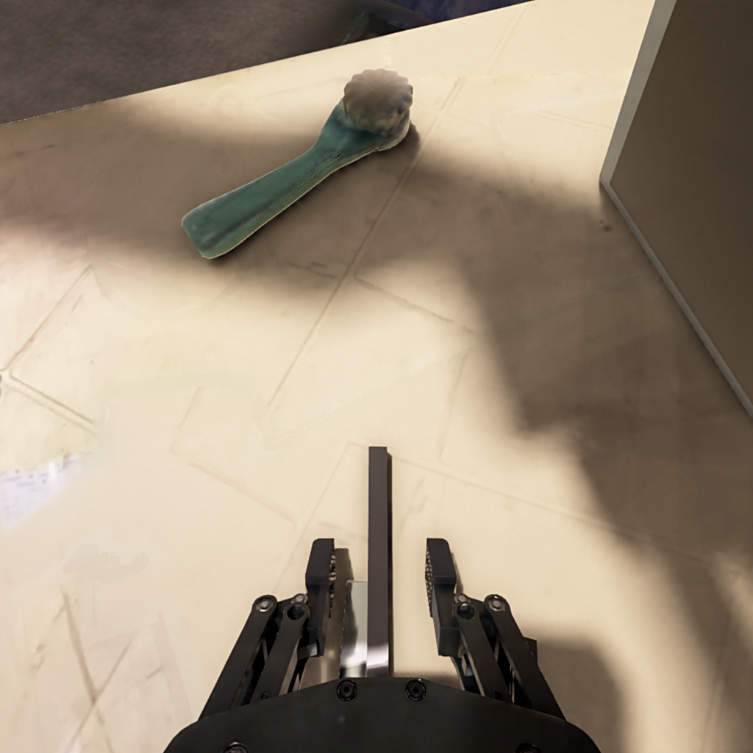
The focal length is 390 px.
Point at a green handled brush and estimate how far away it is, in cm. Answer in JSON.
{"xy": [231, 218], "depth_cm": 19.0}
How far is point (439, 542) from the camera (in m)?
0.143
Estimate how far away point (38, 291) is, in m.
0.194
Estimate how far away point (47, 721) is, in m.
0.143
